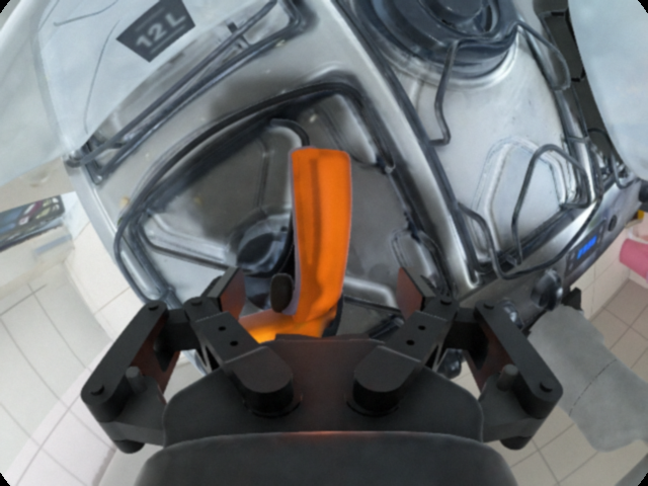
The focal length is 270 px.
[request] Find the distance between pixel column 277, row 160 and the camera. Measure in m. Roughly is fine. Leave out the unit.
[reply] 0.20
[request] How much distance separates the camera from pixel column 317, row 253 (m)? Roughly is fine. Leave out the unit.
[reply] 0.15
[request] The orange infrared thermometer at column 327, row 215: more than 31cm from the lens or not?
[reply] no
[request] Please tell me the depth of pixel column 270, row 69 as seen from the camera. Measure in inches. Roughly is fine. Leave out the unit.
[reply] 7
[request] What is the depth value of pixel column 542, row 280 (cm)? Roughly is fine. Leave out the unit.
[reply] 23
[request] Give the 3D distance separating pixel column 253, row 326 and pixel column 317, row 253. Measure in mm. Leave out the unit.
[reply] 68
